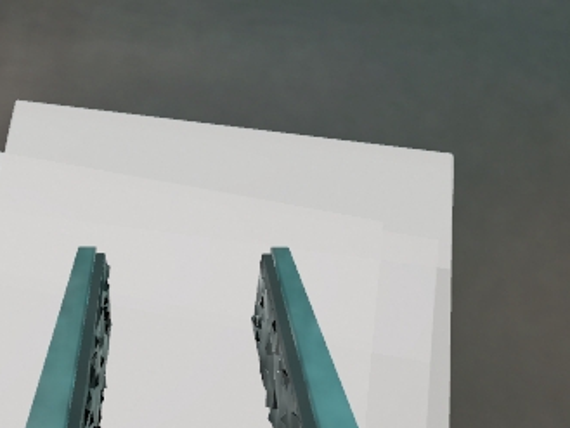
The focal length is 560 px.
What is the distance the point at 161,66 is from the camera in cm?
18.4

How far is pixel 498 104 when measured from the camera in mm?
206

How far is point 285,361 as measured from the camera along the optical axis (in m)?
0.101

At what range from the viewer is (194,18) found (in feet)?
0.625

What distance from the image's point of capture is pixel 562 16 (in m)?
0.220

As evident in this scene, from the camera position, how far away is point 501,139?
0.203m

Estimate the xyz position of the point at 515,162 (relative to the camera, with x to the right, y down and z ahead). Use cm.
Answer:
(7.1, -1.8, 20.2)

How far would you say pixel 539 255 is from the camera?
19.5cm

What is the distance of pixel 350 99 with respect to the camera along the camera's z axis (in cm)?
19.5

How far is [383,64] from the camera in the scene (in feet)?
0.659

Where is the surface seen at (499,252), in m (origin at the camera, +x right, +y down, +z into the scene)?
(0.063, 0.011, 0.193)
